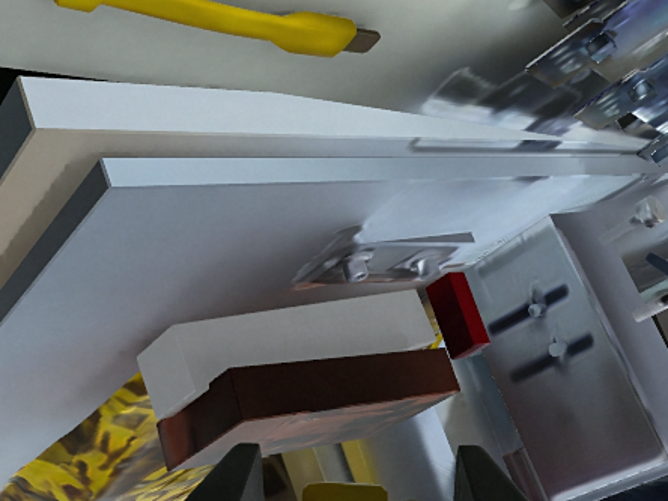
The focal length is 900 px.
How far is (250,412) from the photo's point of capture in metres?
0.25

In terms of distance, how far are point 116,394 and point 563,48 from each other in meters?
0.20

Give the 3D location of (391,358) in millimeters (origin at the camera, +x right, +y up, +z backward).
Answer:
(19, -35, -289)

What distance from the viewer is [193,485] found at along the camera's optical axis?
41.7 cm

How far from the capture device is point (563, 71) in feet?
0.64

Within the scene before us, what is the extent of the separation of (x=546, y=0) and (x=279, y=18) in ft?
0.18

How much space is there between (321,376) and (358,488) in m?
0.16

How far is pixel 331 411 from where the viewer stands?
10.54 inches

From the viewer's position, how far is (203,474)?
40.3cm

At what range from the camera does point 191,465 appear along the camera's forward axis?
0.28m

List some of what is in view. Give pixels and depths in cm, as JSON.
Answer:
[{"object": "reddish-brown rectangular block", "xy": [252, 412], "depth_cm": 24.9}]

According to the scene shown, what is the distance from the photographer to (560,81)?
0.649ft

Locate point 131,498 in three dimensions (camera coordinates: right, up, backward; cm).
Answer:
(-8.8, -10.8, -39.3)

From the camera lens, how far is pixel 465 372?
0.52 m

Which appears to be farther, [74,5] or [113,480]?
[113,480]

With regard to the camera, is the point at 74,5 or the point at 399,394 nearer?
the point at 74,5

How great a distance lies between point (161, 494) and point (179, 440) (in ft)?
0.49
